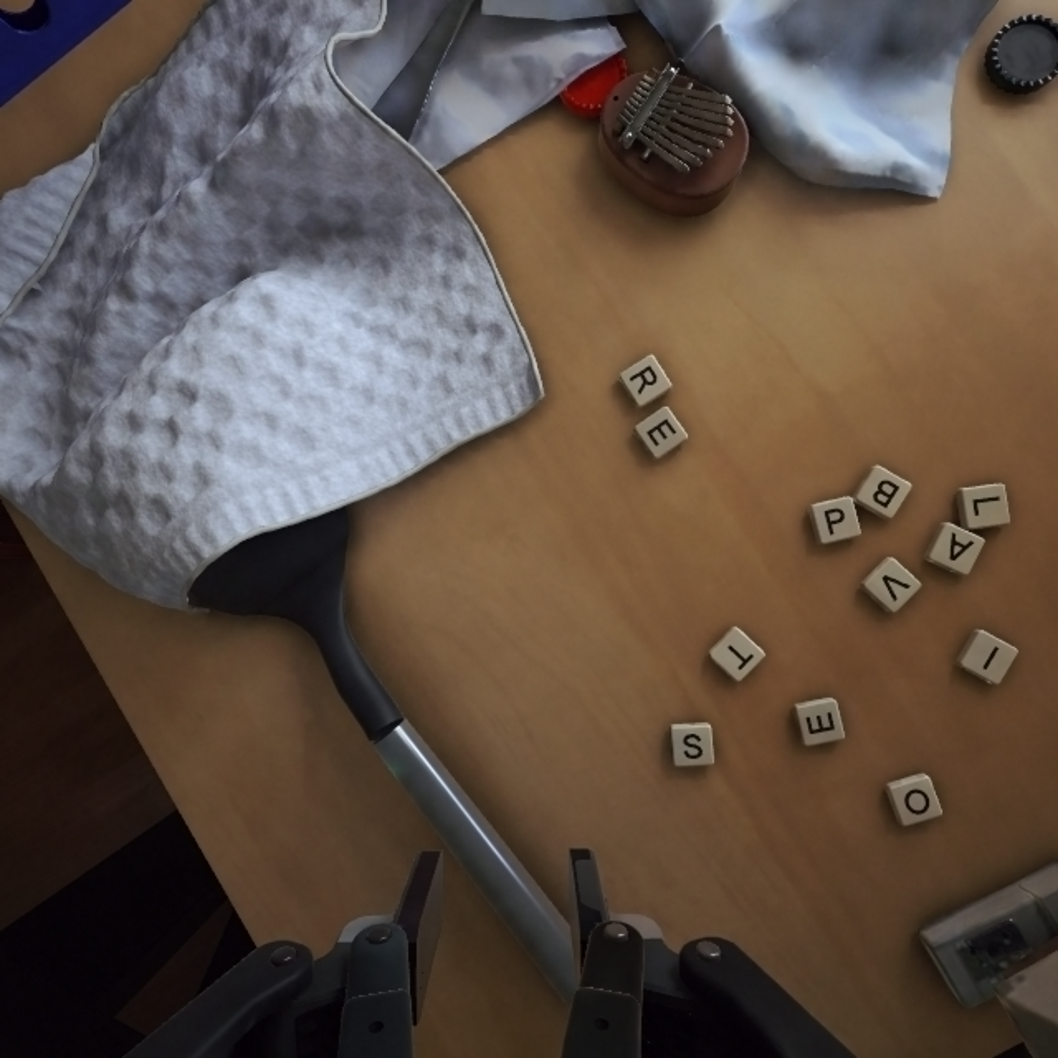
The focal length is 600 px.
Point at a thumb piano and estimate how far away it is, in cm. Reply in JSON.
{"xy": [673, 114], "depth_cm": 26.5}
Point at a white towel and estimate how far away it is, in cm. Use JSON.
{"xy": [215, 324], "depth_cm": 25.7}
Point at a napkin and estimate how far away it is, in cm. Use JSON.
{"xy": [465, 109], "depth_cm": 29.2}
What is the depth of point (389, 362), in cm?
28.5
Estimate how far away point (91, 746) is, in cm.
110.3
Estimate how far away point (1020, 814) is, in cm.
26.9
